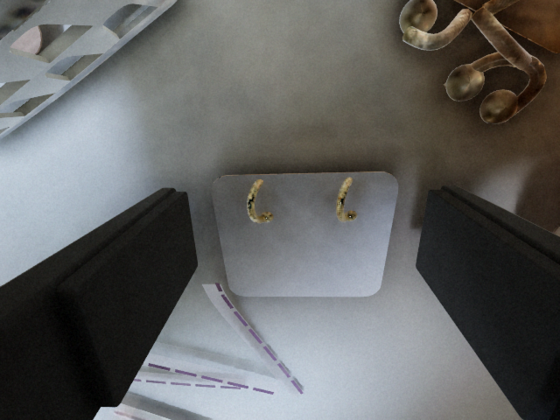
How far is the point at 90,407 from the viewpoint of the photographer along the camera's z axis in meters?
0.04

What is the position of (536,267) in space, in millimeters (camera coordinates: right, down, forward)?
(35, 8, 39)

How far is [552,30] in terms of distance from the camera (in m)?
0.07

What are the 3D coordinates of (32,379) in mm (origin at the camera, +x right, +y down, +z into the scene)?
(-29, 20, 34)

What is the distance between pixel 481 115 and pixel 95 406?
0.322 feet

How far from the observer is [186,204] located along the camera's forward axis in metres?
0.07

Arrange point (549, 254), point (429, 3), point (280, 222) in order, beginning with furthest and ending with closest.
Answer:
point (280, 222), point (429, 3), point (549, 254)

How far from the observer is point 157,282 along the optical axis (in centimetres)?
5.8

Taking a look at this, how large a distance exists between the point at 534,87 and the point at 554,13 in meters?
0.02

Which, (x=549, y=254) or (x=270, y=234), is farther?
(x=270, y=234)

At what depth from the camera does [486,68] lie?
0.07 m

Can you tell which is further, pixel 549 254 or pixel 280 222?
pixel 280 222

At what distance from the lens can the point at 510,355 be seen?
0.144 ft

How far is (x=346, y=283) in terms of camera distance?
3.72 inches

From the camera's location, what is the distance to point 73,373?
0.04 meters

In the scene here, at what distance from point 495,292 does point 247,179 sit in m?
0.06

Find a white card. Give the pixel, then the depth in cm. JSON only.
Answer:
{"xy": [348, 219], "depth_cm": 8.1}

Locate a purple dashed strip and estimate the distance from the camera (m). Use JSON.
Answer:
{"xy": [249, 336], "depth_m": 0.107}

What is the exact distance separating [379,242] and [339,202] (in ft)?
0.07
